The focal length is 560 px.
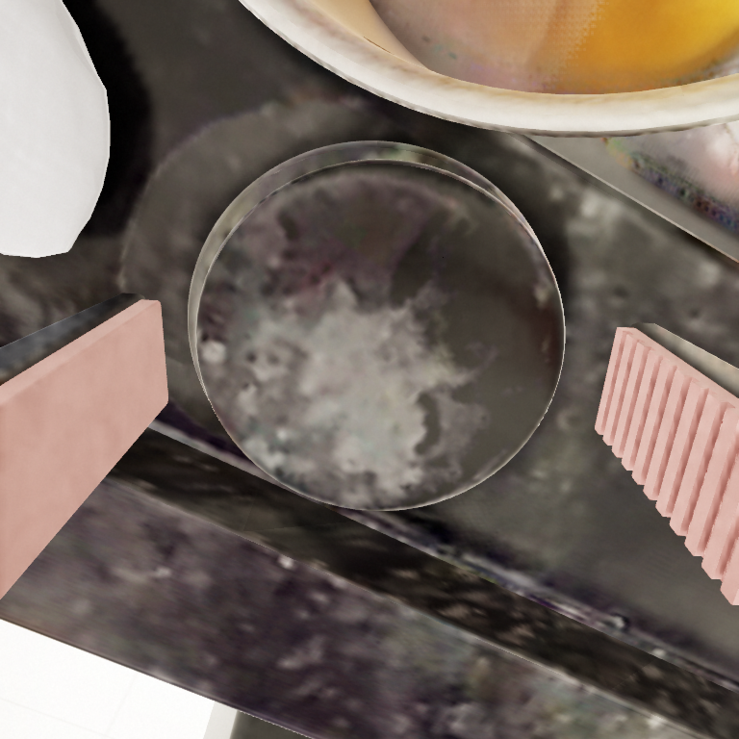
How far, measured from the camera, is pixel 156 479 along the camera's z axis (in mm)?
119

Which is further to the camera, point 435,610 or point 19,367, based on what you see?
point 435,610

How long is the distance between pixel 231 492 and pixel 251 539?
1.4 cm

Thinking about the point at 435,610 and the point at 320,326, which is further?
the point at 435,610

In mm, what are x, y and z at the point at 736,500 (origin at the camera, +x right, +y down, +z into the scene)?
(41, 15, 62)

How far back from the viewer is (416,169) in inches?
3.68

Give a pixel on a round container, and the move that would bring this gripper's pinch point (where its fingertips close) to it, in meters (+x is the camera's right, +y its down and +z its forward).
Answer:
(351, 402), offset (-0.006, 0.012, -0.003)

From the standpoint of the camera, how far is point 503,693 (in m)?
0.131

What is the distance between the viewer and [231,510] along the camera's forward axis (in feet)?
0.402

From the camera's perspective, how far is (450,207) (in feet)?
0.311

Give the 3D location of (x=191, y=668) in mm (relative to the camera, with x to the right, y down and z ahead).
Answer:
(-42, 70, 131)

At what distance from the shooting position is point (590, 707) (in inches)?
5.22

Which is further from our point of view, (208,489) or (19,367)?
(208,489)

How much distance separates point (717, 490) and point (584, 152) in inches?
8.23

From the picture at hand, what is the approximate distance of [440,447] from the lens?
0.111 meters

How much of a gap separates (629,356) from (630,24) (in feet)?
0.359

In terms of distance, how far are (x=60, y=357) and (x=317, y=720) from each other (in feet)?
0.370

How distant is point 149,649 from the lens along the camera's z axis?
129 mm
